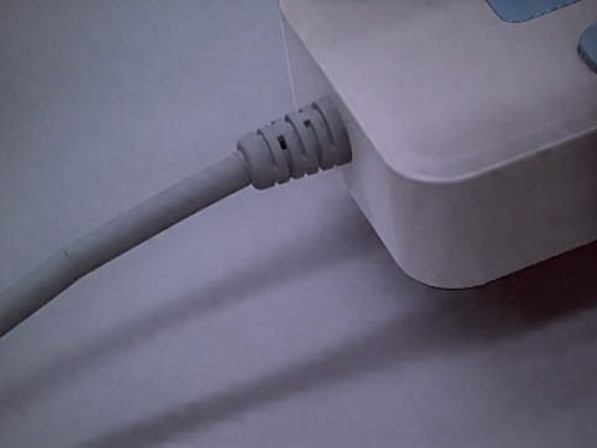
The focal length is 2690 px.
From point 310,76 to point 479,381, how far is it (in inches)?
2.45

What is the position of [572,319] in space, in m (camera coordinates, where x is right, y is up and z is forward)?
(0.050, -0.017, 0.487)

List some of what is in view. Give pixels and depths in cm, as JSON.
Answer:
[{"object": "grey power cord", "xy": [161, 208], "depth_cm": 46.8}]

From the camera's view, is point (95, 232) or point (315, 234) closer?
point (95, 232)

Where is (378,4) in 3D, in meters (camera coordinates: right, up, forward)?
(0.014, 0.039, 0.481)

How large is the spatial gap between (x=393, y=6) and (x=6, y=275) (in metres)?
0.09

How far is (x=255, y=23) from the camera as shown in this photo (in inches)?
22.04

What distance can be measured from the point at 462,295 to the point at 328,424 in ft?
0.13

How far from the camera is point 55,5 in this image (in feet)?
1.88

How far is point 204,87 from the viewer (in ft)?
1.79

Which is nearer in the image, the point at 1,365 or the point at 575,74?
the point at 575,74

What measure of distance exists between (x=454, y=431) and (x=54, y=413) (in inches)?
2.87

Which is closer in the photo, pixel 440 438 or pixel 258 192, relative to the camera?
pixel 440 438

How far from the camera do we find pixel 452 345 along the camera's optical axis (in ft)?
1.59

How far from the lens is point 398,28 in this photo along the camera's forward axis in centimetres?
47.5

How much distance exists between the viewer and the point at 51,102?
549 millimetres

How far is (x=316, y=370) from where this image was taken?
1.592 ft

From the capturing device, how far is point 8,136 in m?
0.54
